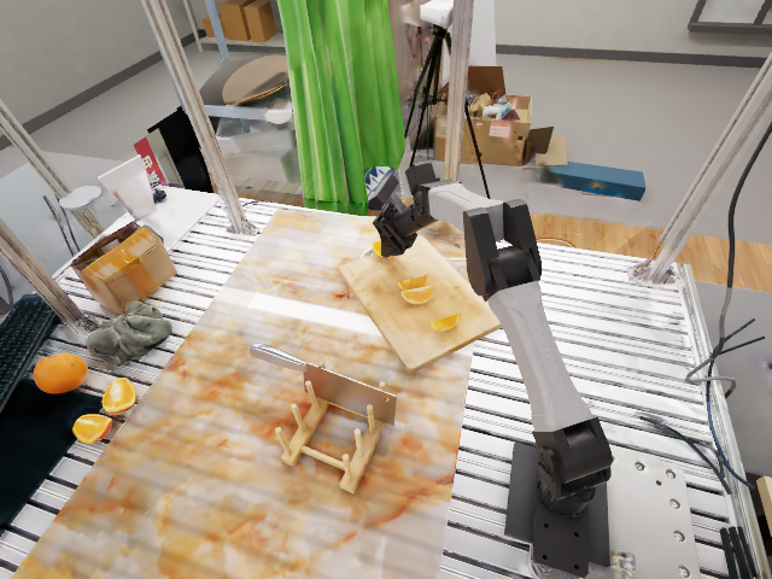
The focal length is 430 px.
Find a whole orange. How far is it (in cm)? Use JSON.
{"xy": [59, 368], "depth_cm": 79.7}
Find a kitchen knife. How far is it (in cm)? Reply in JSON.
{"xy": [358, 398], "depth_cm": 73.8}
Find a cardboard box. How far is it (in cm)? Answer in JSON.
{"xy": [135, 264], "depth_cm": 95.0}
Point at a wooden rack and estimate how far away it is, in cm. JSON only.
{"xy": [368, 437], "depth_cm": 73.1}
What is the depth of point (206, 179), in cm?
237.6
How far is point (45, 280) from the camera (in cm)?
83.9
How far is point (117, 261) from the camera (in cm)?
93.3
